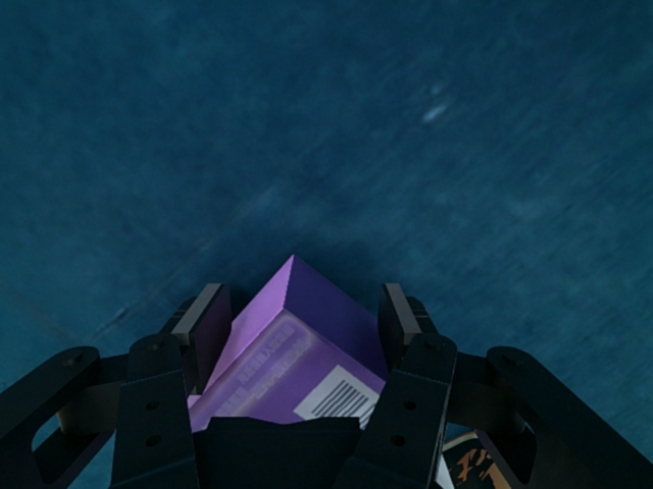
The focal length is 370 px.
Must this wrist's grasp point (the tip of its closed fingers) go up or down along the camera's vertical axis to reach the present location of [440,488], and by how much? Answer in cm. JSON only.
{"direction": "down", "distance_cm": 1.6}

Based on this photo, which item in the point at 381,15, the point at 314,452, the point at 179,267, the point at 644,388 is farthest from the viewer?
the point at 644,388

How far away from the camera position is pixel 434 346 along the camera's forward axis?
0.095 metres

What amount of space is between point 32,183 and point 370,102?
0.131 meters

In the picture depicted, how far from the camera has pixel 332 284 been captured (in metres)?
0.151

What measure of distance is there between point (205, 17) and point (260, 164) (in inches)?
1.97

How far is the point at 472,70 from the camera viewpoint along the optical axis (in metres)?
0.127

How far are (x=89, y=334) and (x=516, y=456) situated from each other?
167mm

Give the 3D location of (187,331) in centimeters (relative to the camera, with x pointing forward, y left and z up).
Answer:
(10.6, 4.0, -2.5)

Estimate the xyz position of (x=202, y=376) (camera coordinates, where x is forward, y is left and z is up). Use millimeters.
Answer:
(112, 38, -41)

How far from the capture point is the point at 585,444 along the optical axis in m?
0.068

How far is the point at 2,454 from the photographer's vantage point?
0.069 m

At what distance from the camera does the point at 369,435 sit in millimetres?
63

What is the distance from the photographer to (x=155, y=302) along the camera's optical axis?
0.156 m

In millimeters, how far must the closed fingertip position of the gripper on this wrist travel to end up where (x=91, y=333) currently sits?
98

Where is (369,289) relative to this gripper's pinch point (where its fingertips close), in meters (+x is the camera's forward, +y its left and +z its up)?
(0.014, -0.027, 0.005)

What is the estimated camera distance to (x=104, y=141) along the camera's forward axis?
0.438 ft

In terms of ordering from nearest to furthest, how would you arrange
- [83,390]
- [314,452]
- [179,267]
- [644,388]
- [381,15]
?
[314,452]
[83,390]
[381,15]
[179,267]
[644,388]

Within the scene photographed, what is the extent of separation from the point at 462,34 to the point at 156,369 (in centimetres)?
13.8

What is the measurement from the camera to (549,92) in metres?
0.129

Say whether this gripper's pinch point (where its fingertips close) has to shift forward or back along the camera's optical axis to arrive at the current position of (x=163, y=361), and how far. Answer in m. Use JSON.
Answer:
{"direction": "back", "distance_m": 0.050}

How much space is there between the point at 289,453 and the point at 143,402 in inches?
1.18

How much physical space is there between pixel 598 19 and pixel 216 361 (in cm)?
17.3

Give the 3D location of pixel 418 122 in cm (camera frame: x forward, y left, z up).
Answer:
(13.2, -3.3, 4.4)

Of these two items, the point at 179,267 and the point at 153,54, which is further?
the point at 179,267

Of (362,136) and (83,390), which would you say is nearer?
(83,390)

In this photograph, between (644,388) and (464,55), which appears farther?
(644,388)
